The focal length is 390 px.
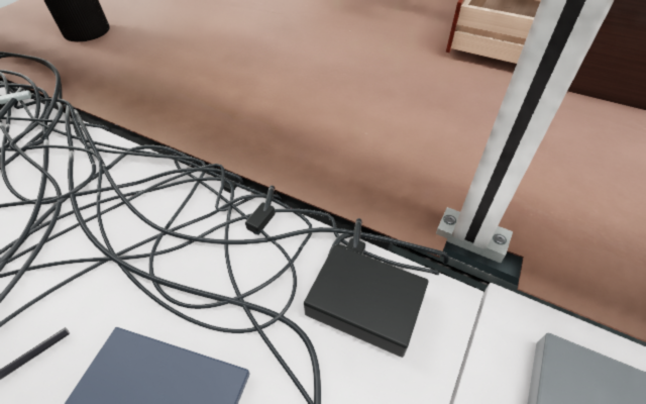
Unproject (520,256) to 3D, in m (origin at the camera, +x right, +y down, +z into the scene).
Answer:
(0.230, 0.063, 0.453)

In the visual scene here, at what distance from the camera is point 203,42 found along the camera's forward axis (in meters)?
0.794

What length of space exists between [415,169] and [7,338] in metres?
0.516

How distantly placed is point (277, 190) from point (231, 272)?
133mm

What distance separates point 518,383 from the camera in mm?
368

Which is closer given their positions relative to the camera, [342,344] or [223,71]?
[342,344]

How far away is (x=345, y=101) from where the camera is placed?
65.5cm

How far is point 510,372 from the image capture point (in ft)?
1.229

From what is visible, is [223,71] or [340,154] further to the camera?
[223,71]

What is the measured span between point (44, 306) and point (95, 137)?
290mm

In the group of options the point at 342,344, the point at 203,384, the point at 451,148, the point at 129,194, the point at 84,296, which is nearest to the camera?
the point at 203,384

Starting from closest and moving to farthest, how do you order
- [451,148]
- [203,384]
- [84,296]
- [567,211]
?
[203,384] < [84,296] < [567,211] < [451,148]

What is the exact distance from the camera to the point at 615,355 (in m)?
0.383

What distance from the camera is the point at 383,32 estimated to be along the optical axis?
80.9 centimetres

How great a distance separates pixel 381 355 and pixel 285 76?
0.515 meters

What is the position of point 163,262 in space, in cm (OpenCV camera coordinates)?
(-19.0, 7.1, 46.2)

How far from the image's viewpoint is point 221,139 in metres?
0.596

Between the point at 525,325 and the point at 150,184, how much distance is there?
1.634 ft

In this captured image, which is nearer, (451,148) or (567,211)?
(567,211)

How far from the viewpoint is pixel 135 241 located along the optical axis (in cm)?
48.2

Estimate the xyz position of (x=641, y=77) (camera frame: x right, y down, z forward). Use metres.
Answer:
(0.488, -0.191, 0.596)

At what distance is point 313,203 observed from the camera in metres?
0.510

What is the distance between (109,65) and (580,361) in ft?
2.807
